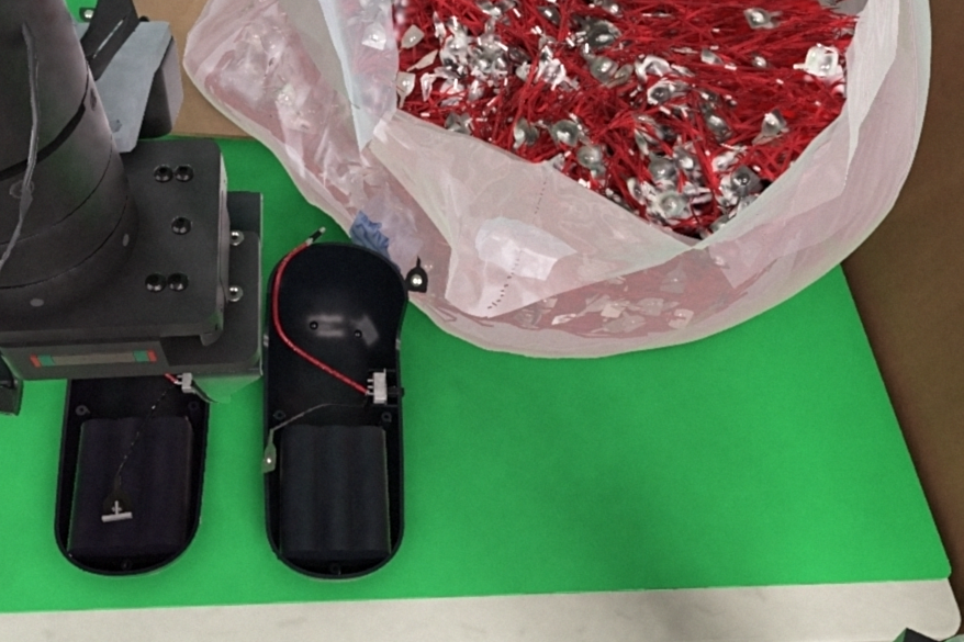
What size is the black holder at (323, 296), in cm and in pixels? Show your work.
Real span ≈ 14.2 cm
Opposite edges: (331, 581), (337, 241)
Span in pixels = √((337 - 331)² + (581 - 241)²) = 340 px
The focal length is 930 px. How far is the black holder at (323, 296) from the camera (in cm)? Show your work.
Distance = focal length × real span / span in pixels = 930 × 14.2 / 340 = 38.8 cm
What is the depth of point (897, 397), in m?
0.470
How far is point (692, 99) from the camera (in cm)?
42.1
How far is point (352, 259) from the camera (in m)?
0.407
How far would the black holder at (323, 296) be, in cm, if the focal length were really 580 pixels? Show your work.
Distance = focal length × real span / span in pixels = 580 × 14.2 / 340 = 24.2 cm
